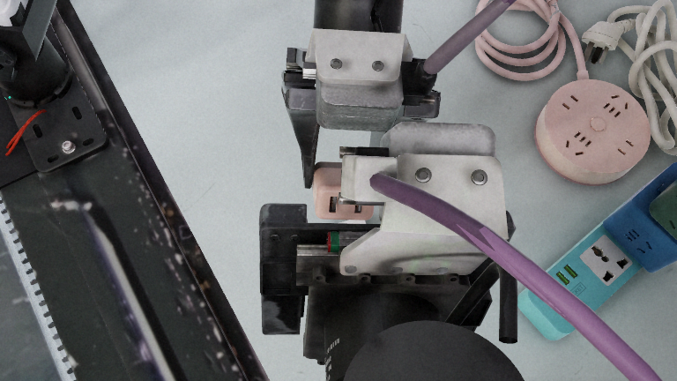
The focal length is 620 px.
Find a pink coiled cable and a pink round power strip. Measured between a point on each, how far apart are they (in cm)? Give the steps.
Pink coiled cable: at (536, 6), depth ≈ 66.4 cm
Pink round power strip: at (576, 139), depth ≈ 58.7 cm
Gap across the image ≈ 14.9 cm
Depth gap = 66.4 − 58.7 = 7.7 cm
Total distance = √(gap across the image² + depth gap²) = √(14.9² + 7.7²) = 16.8 cm
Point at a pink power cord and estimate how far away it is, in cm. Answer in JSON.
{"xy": [565, 24], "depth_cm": 65.3}
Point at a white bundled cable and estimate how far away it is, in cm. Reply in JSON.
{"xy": [601, 39], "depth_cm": 62.7}
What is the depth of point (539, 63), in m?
0.654
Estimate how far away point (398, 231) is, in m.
0.232
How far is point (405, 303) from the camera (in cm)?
28.1
